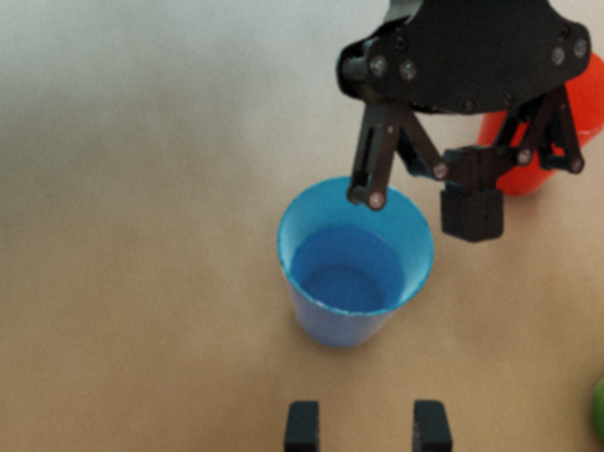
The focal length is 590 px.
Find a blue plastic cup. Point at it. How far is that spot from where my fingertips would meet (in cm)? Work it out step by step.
Where the fingertips would meet: pixel (366, 433), depth ≈ 16.2 cm
Blue plastic cup: pixel (387, 253), depth ≈ 32.2 cm
Forward = object depth − fingertip depth = 32.2 − 16.2 = 16.0 cm
Right of the fingertips ≈ 1.6 cm
Down from the fingertips ≈ -5.4 cm
Total distance = √(forward² + right² + down²) = √(16.0² + 1.6² + (-5.4)²) = 17.0 cm
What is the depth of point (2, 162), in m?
0.37
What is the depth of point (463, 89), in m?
0.20
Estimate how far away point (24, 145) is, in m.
0.37
